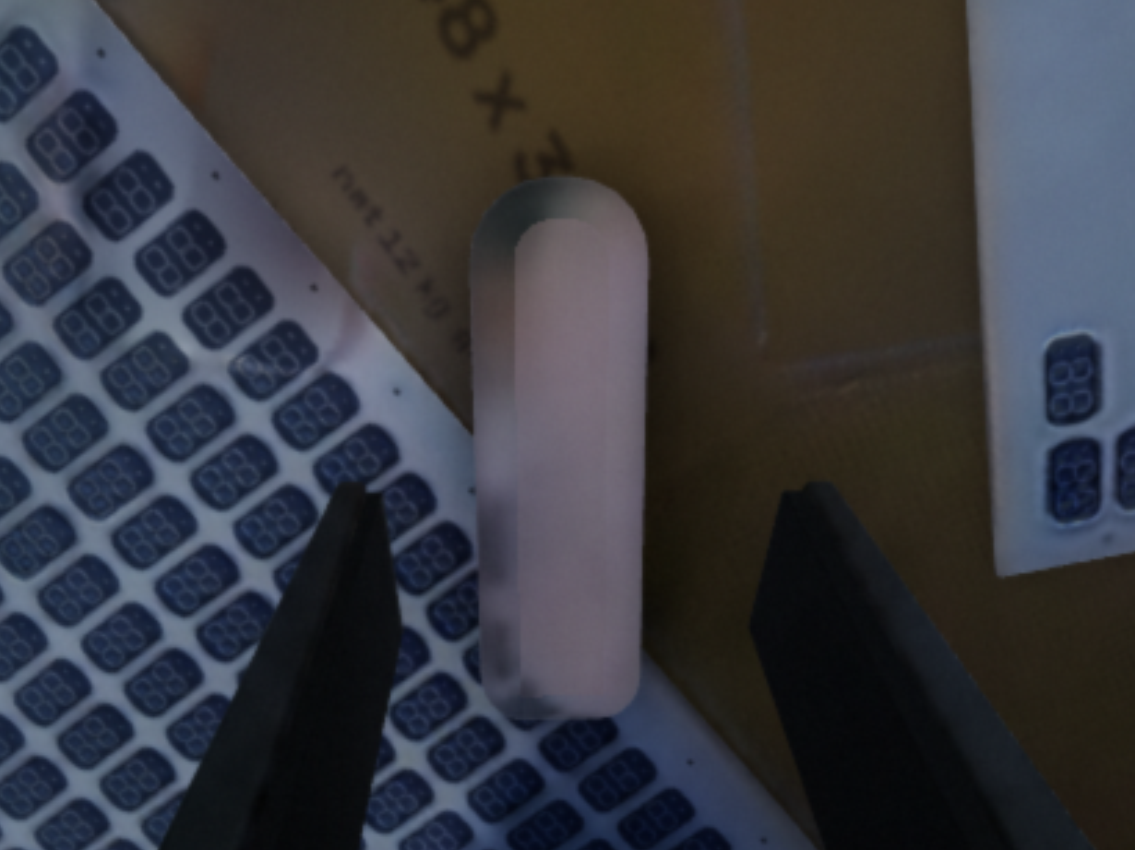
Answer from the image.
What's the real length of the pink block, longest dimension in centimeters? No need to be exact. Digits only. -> 9
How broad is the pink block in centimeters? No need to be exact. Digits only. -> 3
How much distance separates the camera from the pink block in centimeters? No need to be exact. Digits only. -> 11
